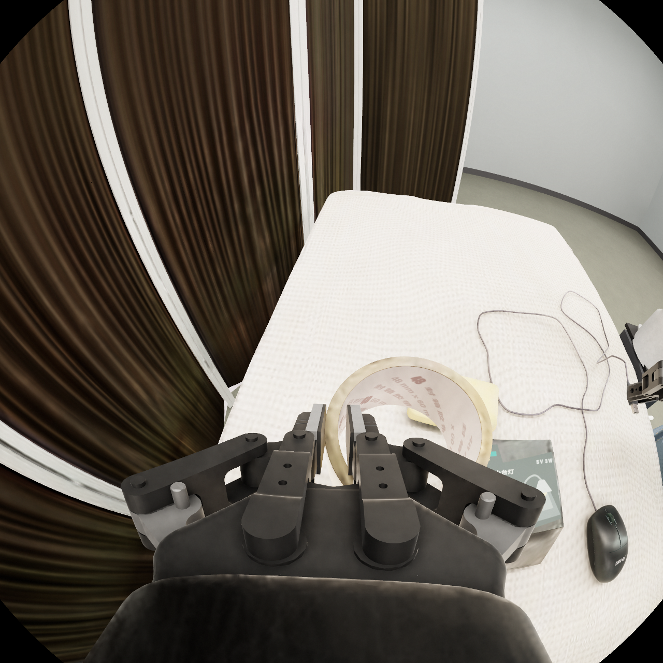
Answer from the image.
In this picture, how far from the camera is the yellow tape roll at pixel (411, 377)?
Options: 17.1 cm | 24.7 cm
17.1 cm
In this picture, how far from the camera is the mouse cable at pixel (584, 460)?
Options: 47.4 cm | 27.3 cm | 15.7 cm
27.3 cm
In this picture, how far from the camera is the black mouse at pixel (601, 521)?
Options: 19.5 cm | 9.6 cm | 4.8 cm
19.5 cm
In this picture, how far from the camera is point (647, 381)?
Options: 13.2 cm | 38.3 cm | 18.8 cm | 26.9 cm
18.8 cm
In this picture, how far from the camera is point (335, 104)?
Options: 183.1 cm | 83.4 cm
83.4 cm
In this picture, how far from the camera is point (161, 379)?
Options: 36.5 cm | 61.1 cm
61.1 cm
